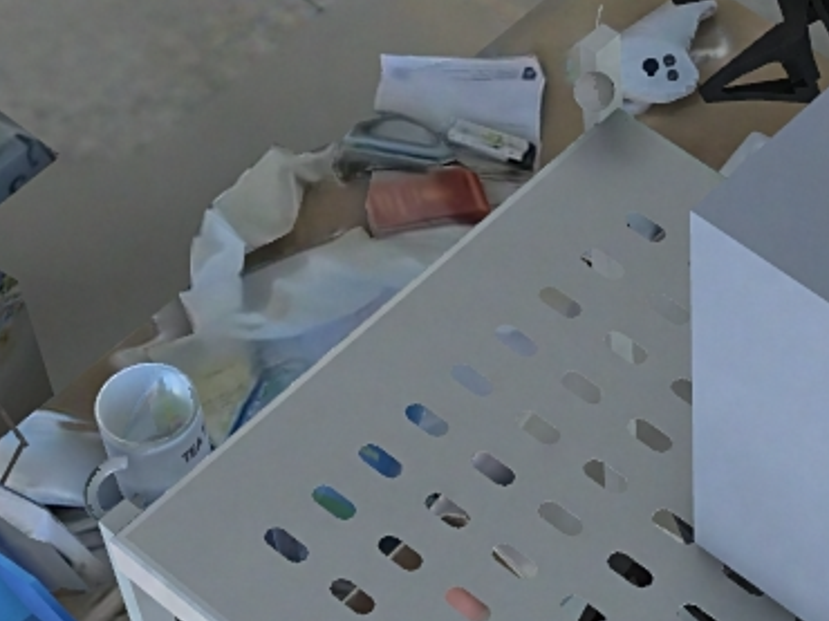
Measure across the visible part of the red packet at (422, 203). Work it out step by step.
True span ≈ 9.9 cm
Edge pixels: (365, 208), (486, 199)
Span in pixels = √((486 − 365)² + (208 − 199)²) = 121 px
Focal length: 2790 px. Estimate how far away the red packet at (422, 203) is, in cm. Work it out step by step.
Distance from the camera = focal length × true span ÷ span in pixels = 2790 × 9.9 ÷ 121 = 228.3 cm
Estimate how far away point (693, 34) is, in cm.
232.7
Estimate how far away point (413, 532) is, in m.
1.19
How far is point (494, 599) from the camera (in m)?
1.17
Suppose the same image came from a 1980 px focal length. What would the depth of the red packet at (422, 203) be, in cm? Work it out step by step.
Distance from the camera = focal length × true span ÷ span in pixels = 1980 × 9.9 ÷ 121 = 162.0 cm
